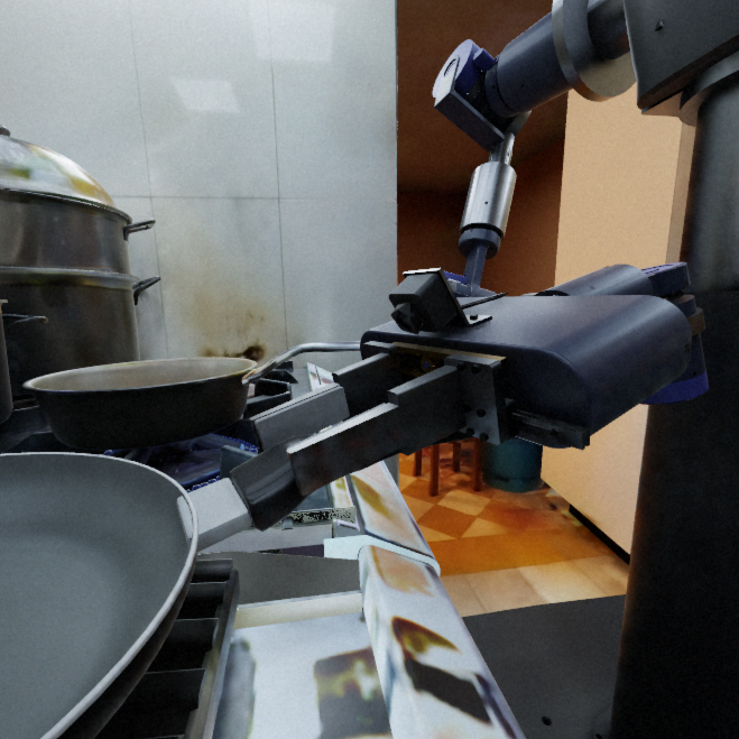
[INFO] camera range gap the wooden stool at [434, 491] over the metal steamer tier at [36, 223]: 149 centimeters.
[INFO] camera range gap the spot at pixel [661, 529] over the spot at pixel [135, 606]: 26 centimeters.
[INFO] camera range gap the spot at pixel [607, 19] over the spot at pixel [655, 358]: 31 centimeters.
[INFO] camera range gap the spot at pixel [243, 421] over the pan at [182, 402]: 8 centimeters.
